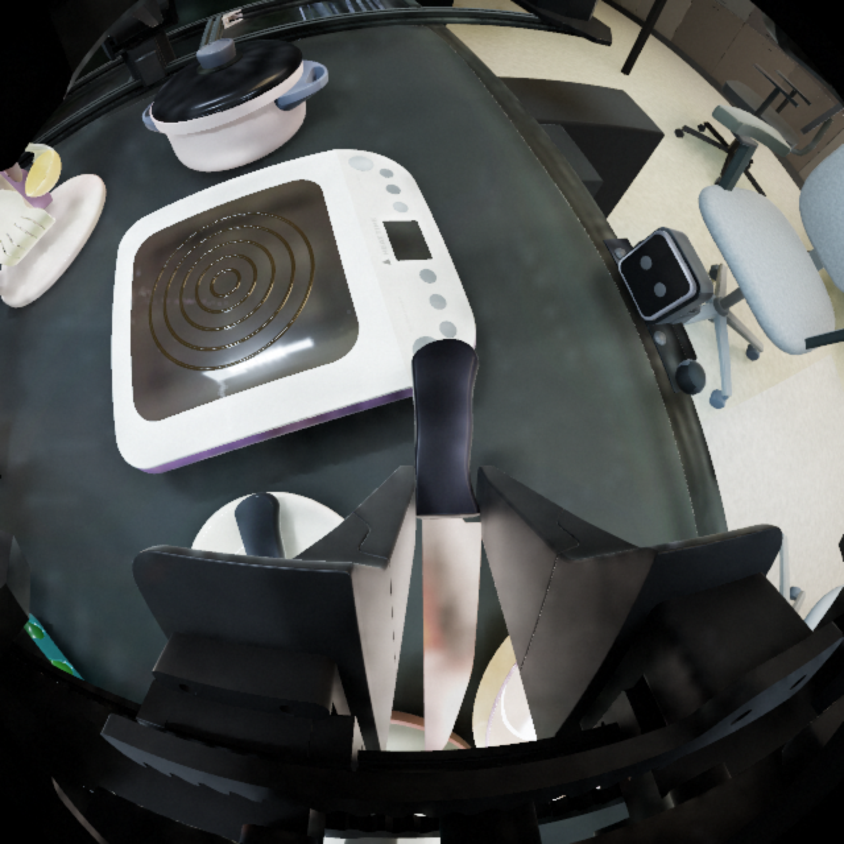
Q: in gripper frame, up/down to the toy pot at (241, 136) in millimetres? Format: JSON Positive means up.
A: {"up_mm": 163}
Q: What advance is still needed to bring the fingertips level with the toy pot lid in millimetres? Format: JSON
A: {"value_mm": 134}
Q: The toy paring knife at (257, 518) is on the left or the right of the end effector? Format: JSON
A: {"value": "left"}
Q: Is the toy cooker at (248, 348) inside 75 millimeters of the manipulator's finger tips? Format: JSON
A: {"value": false}
